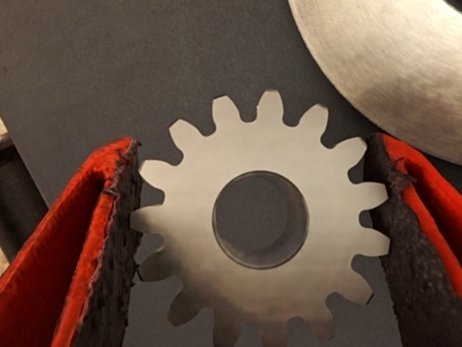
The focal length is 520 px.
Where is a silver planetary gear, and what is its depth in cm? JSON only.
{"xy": [257, 297], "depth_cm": 8.1}
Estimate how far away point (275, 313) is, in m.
0.081
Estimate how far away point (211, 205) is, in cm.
8.3
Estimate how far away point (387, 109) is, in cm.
16.5
